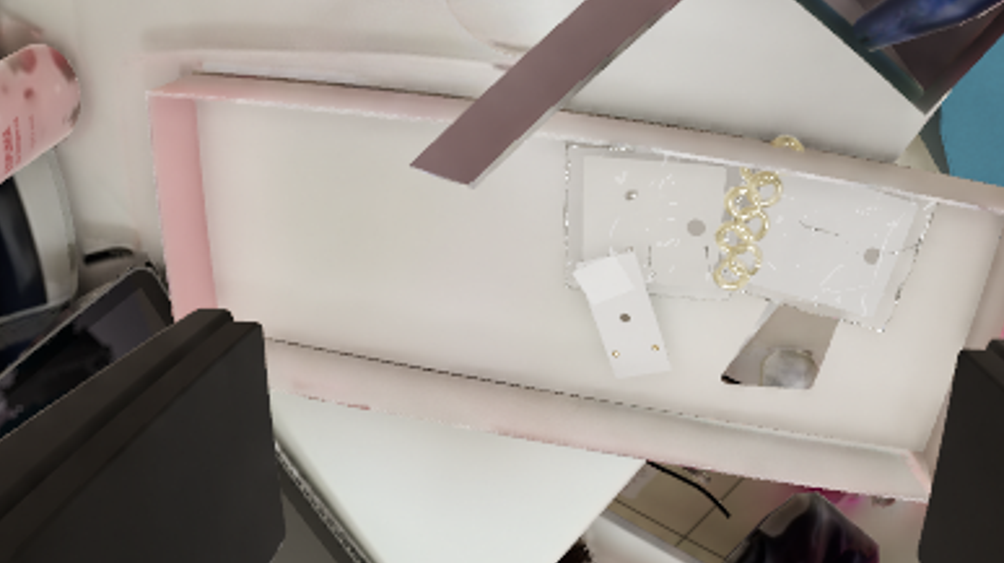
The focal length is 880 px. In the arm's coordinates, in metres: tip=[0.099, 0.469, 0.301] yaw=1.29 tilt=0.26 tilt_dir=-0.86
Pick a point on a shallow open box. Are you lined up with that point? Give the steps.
Shallow open box: pixel (234, 154)
Where the gripper would land: (710, 7)
Offset right in the picture ≈ -0.182 m
Offset up in the picture ≈ -0.064 m
Picture right, in the arm's axes = (cos(yaw), sin(yaw)) = (cos(1.29), sin(1.29)) = (0.277, 0.961)
Picture up, in the arm's axes = (-sin(yaw), cos(yaw)) = (-0.961, 0.277)
Move = offset right × picture right + offset up × picture up = -0.182 × (0.277, 0.961) + (-0.064) × (-0.961, 0.277) = (0.011, -0.193) m
New position = tip + move = (0.099, 0.469) + (0.011, -0.193) = (0.110, 0.276) m
Distance to move = √(0.011² + (-0.193)²) = 0.193 m
Lined up (within 0.02 m)? 0.193 ≥ 0.02, so no
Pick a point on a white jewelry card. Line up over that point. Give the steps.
White jewelry card: pixel (670, 206)
Where the gripper would land: (710, 7)
Offset right in the picture ≈ -0.009 m
Offset up in the picture ≈ -0.070 m
Picture right, in the arm's axes = (cos(yaw), sin(yaw)) = (cos(1.29), sin(1.29)) = (0.277, 0.961)
Picture up, in the arm's axes = (-sin(yaw), cos(yaw)) = (-0.961, 0.277)
Move = offset right × picture right + offset up × picture up = -0.009 × (0.277, 0.961) + (-0.070) × (-0.961, 0.277) = (0.065, -0.028) m
New position = tip + move = (0.099, 0.469) + (0.065, -0.028) = (0.164, 0.441) m
Distance to move = √(0.065² + (-0.028)²) = 0.071 m
Lined up before moving (within 0.02 m)? 0.071 ≥ 0.02, so no
